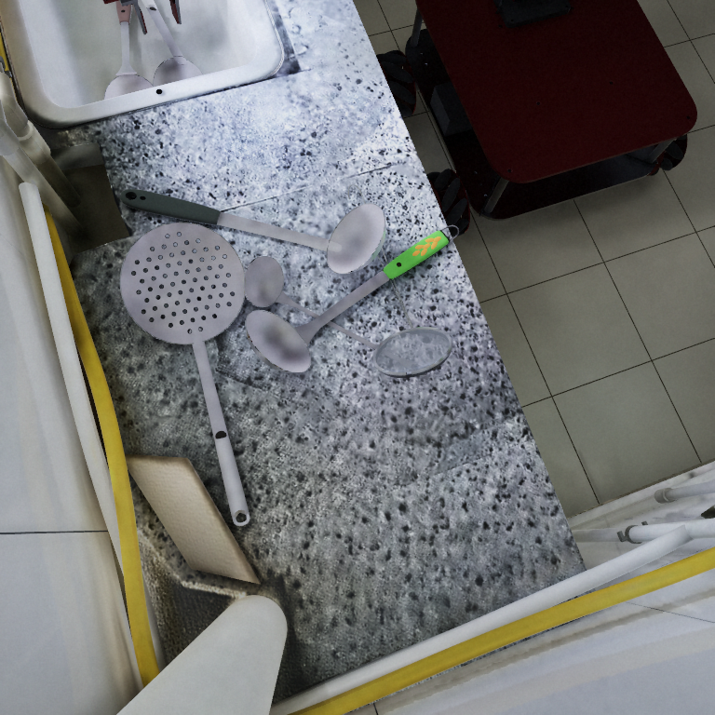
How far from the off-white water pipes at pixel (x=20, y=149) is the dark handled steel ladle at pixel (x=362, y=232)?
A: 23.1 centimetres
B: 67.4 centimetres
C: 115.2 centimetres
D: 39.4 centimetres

D

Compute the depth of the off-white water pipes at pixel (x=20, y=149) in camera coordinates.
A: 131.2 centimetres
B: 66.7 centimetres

B

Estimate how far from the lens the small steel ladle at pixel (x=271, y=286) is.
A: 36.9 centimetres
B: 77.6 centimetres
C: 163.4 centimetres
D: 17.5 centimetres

B

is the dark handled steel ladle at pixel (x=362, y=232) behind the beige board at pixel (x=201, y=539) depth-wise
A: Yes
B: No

A

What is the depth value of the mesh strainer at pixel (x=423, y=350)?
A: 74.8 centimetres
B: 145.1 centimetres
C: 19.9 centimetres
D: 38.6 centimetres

A

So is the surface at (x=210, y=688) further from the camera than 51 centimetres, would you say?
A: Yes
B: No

B

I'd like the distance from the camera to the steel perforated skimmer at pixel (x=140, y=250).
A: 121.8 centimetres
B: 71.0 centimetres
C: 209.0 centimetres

B

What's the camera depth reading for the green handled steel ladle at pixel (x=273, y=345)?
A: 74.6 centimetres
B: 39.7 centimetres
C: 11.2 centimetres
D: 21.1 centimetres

A

